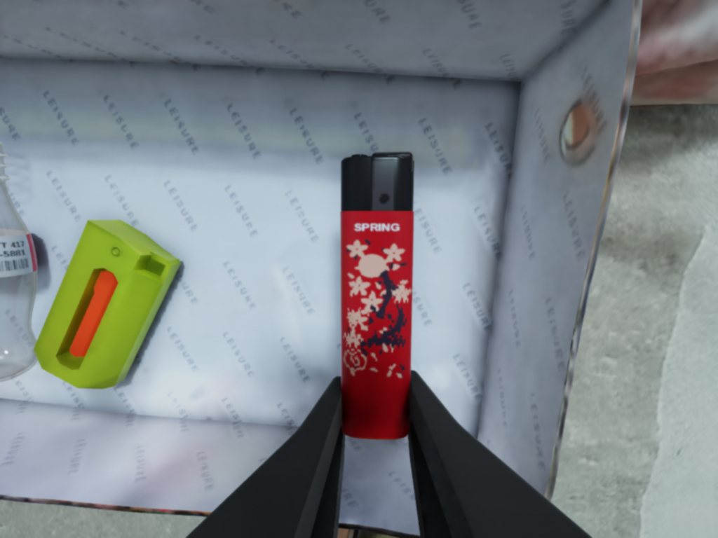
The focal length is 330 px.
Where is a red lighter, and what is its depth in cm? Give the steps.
Pixel: (375, 198)
Opposite edges: (374, 439), (377, 152)
Span in pixels = sqrt((377 - 374)^2 + (439 - 152)^2) = 287 px
Real span ≈ 8.1 cm
Distance = focal length * real span / span in pixels = 330 * 8.1 / 287 = 9.3 cm
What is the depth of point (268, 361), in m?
0.16
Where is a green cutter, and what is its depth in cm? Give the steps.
Pixel: (93, 329)
Opposite edges: (66, 381), (139, 231)
Span in pixels = sqrt((139 - 66)^2 + (381 - 231)^2) = 167 px
Real span ≈ 7.3 cm
Distance = focal length * real span / span in pixels = 330 * 7.3 / 167 = 14.4 cm
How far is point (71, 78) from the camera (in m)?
0.14
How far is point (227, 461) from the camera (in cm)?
13.8
